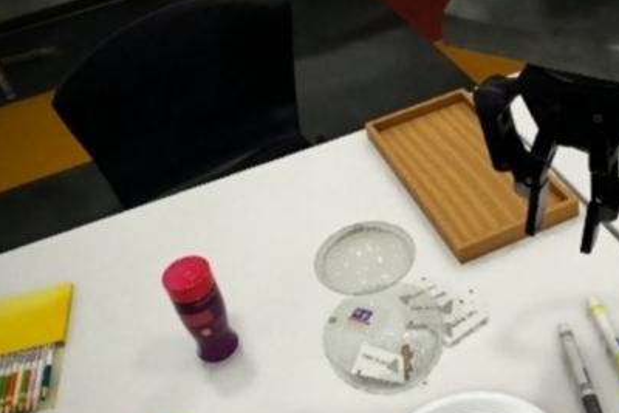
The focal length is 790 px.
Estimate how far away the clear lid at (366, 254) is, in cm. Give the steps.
Real size ≈ 12.1 cm
Edge pixels: (314, 269), (412, 242)
Size in pixels = √((412 - 314)² + (269 - 242)²) = 102 px
Distance from the camera = focal length · real size / size in pixels = 790 · 12.1 / 102 = 93.7 cm
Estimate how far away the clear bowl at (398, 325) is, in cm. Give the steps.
Real size ≈ 12.2 cm
Edge pixels: (331, 366), (442, 310)
Size in pixels = √((442 - 331)² + (366 - 310)²) = 124 px
Distance from the camera = focal length · real size / size in pixels = 790 · 12.2 / 124 = 77.7 cm
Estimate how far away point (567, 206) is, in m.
0.94
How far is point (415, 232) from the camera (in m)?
0.98
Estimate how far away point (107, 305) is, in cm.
96.8
